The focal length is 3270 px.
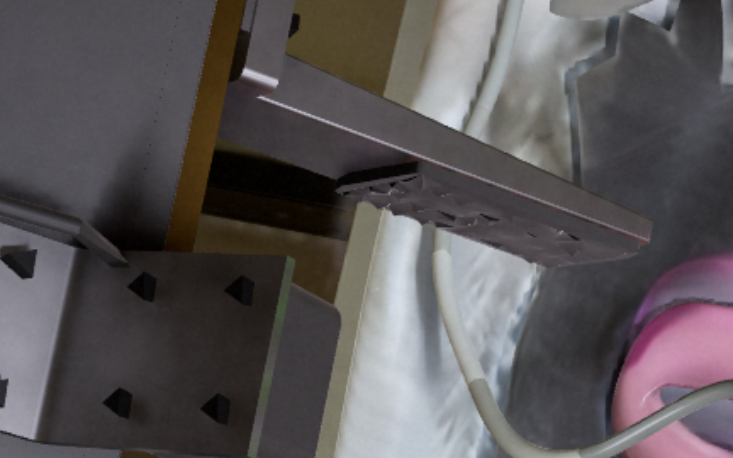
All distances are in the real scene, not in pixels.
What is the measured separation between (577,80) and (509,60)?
17 millimetres

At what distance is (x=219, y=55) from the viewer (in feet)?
1.540

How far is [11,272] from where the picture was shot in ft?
1.444

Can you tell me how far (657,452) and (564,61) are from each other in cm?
9.3

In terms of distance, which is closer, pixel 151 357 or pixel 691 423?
pixel 151 357

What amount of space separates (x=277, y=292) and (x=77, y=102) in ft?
0.149

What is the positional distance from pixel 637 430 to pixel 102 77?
8.81 inches

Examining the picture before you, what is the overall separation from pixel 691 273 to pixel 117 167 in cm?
27.3

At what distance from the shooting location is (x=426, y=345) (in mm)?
700

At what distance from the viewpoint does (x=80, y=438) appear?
1.430ft

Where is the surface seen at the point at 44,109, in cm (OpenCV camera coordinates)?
(-4.4, -1.6, 44.8)

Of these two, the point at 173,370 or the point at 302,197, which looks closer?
the point at 173,370

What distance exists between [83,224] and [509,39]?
0.281 m

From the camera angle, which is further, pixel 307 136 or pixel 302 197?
pixel 302 197

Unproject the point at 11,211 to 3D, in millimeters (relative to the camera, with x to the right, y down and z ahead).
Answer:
(-47, -2, 434)

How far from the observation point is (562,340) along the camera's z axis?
70.5 cm

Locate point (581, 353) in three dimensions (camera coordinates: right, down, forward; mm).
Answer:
(46, 27, 703)

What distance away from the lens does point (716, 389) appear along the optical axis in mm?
647

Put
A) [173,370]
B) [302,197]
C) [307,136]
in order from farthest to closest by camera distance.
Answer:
[302,197] → [307,136] → [173,370]

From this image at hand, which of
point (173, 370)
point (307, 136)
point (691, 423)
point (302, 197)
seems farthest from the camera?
point (302, 197)

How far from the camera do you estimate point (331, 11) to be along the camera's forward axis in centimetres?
140.5

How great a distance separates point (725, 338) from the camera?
2.276 ft

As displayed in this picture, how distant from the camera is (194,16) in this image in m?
0.462
